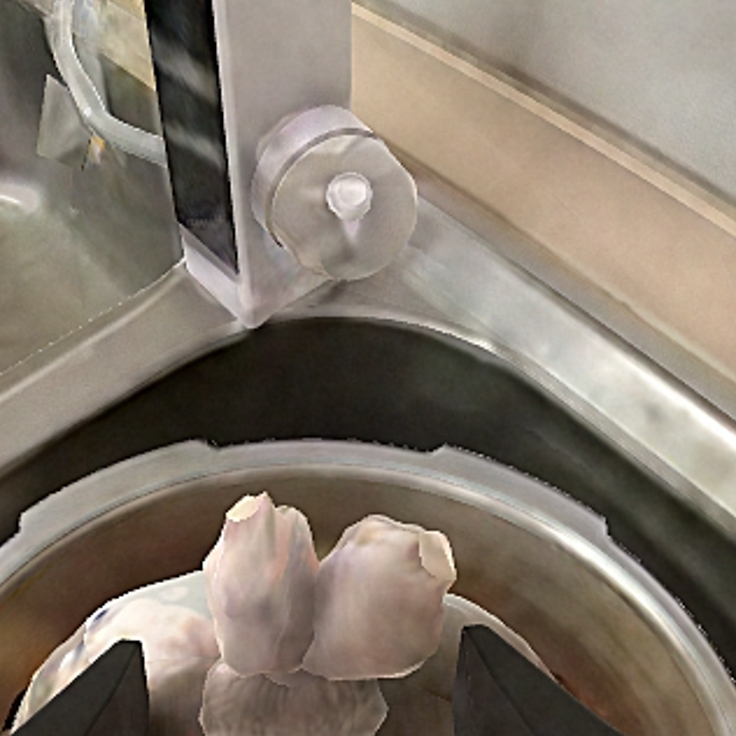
Q: For this image, determine the depth of the spot at <229, 660>. Report lengths in metres.
A: ~0.095 m
Q: Looking at this photo, what's the depth of the spot at <257, 480> in metres?
A: ~0.285 m
Q: what depth is the sink tap knob seen at <320, 199> at
Report lengths in metres.
A: ~0.251 m
